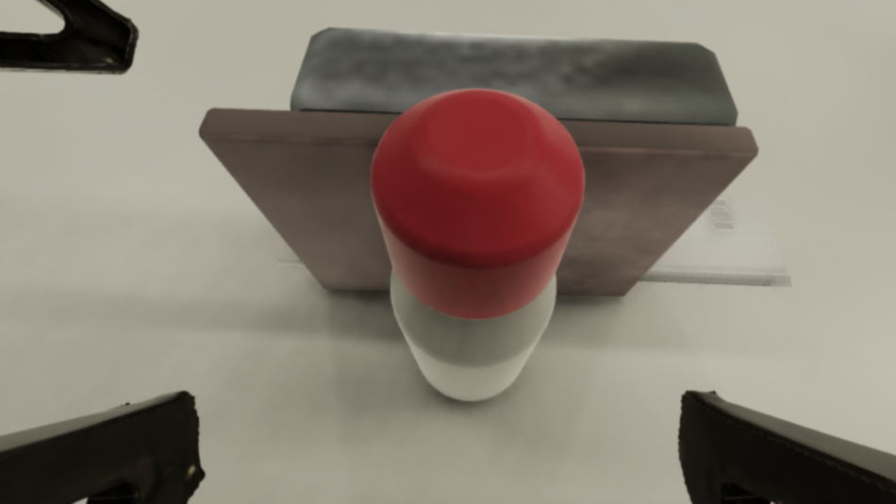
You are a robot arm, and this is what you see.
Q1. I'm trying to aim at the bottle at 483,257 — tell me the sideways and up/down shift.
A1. 0.007 m right and 0.026 m up in the gripper frame.

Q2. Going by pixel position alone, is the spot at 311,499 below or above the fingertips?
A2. In the image, the spot at 311,499 is below the fingertips.

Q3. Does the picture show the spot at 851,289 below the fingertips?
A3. No.

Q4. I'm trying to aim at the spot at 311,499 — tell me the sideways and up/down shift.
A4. 0.071 m left and 0.111 m down in the gripper frame.

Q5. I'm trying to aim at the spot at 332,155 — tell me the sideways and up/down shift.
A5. 0.041 m left and 0.045 m up in the gripper frame.

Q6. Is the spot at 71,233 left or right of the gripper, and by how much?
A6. 0.243 m left, more or less.

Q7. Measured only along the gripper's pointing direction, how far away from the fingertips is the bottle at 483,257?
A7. 0.014 m along the approach axis.

